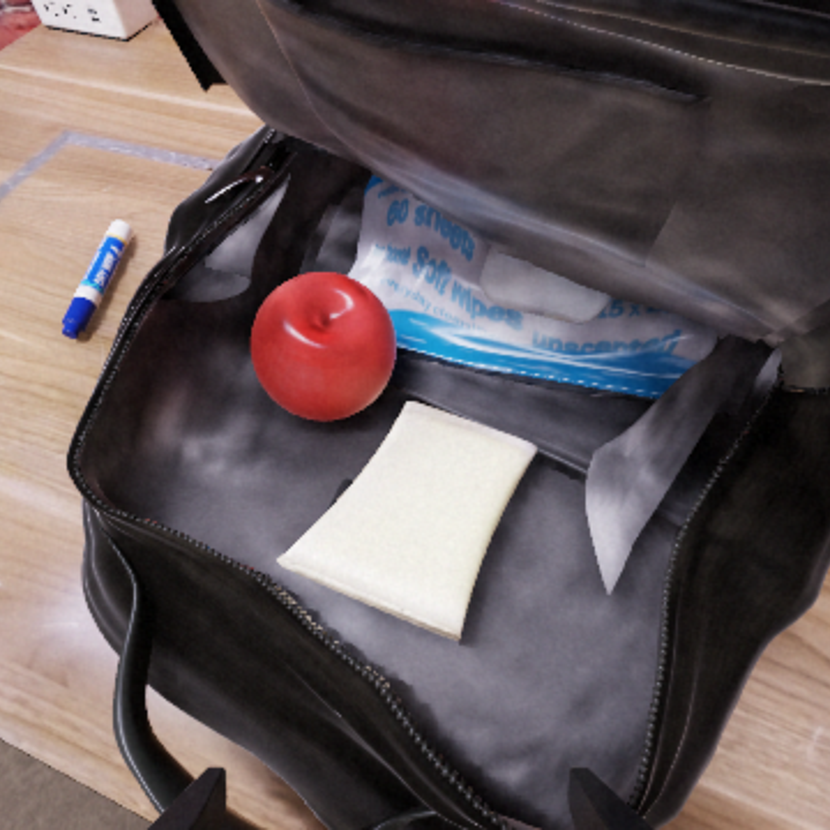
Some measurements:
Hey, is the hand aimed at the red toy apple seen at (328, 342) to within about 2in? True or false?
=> False
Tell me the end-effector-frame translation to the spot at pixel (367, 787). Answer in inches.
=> Left: 0.4in, then down: 2.1in, then forward: 2.1in
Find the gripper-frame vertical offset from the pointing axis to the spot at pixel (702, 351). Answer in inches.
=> Up: 4.1in
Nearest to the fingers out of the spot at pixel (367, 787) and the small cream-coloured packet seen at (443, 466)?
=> The spot at pixel (367, 787)
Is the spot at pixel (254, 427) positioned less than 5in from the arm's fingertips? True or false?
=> False
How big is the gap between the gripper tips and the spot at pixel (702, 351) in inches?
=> Roughly 8.8in
